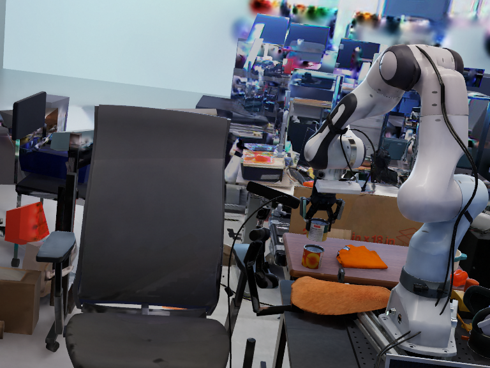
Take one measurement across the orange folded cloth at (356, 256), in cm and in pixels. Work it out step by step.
Actual span ≈ 14.6 cm
Edges: (336, 255), (380, 258)
Span in pixels = sqrt((380 - 336)^2 + (258 - 255)^2) = 44 px
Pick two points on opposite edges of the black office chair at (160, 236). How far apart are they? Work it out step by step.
Actual span ≈ 46.5 cm
Edges: (80, 236), (223, 236)
Span in pixels = 223 - 80 = 143 px
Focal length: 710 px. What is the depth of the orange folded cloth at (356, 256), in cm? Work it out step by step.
Distance from the camera = focal length * actual span / span in pixels = 710 * 14.6 / 44 = 235.6 cm
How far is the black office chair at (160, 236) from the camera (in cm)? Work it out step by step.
Distance from the camera = focal length * actual span / span in pixels = 710 * 46.5 / 143 = 230.9 cm
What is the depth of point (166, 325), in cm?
224.0
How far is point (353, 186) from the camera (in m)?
2.087
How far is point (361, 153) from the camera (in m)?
2.017
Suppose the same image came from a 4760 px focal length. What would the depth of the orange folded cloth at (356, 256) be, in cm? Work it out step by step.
Distance from the camera = focal length * actual span / span in pixels = 4760 * 14.6 / 44 = 1579.5 cm
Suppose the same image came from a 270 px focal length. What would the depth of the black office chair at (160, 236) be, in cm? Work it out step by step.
Distance from the camera = focal length * actual span / span in pixels = 270 * 46.5 / 143 = 87.8 cm
